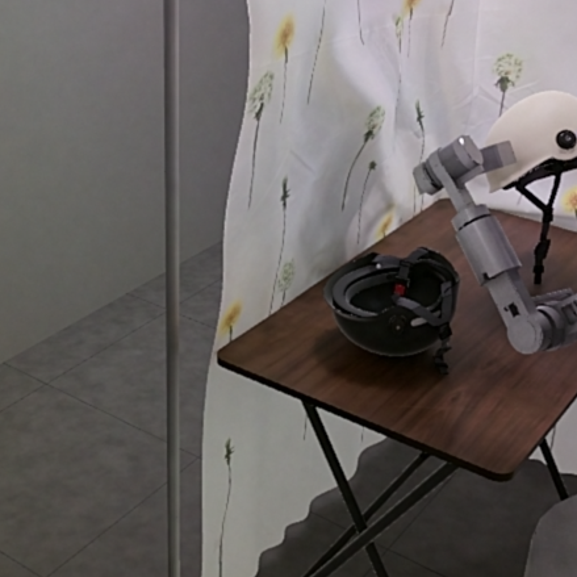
the surface at (220, 0) or the cream helmet at (552, 124) farther away: the surface at (220, 0)
the surface at (200, 220) or the surface at (11, 285) farther away: the surface at (200, 220)
the surface at (41, 184) or the black helmet at (369, 304) farther away: the surface at (41, 184)
the surface at (217, 185) or the surface at (329, 521) farther away: the surface at (217, 185)
Euclidean distance the surface at (11, 285) to the cream helmet at (552, 124): 184 cm
the surface at (397, 476) depth value: 285 cm
real distance the surface at (329, 521) to the black helmet at (369, 304): 85 cm
est. distance the surface at (41, 184) to the surface at (220, 0): 101 cm
